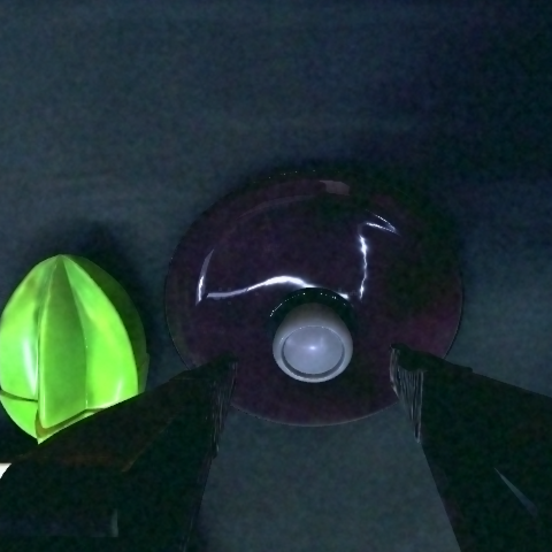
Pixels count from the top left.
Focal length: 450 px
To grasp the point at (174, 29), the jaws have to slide left.
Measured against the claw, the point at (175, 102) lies left.
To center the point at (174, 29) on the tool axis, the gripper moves 4.1 cm to the left and 9.4 cm up.
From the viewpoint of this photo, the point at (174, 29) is 13.1 cm away.
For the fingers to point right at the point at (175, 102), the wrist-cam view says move up.
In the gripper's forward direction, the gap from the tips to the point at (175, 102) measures 3.1 cm.
